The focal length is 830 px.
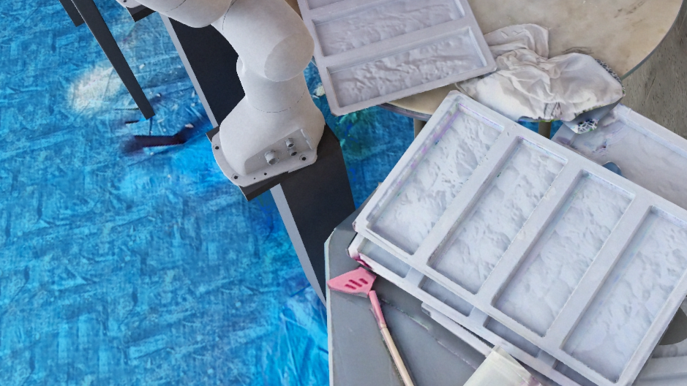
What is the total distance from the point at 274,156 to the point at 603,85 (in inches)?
24.80

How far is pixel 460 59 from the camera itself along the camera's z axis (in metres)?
1.639

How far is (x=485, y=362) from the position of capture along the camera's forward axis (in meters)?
1.349

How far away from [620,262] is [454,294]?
28.8cm

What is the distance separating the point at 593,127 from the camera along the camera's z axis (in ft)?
5.043

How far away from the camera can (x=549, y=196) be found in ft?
4.835

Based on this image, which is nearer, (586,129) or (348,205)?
(586,129)

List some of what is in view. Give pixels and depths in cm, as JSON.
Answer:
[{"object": "pink spatula", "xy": [347, 281], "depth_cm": 152.9}, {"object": "white empty mold", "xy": [571, 271], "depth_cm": 142.9}, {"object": "white rag", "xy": [565, 100], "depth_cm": 154.1}]

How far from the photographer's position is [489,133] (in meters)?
1.567

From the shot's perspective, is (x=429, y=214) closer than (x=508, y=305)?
No

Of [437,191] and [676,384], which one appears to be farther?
[437,191]

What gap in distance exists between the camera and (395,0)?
1.736 m

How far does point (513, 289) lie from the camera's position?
4.709 feet

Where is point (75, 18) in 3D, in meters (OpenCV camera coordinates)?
(-0.922, -0.601, 2.847)

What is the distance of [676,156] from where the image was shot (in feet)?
4.954

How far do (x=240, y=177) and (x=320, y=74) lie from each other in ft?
0.881

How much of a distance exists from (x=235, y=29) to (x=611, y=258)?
732 millimetres

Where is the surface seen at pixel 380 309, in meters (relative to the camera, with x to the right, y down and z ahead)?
(0.066, 0.210, 1.495)
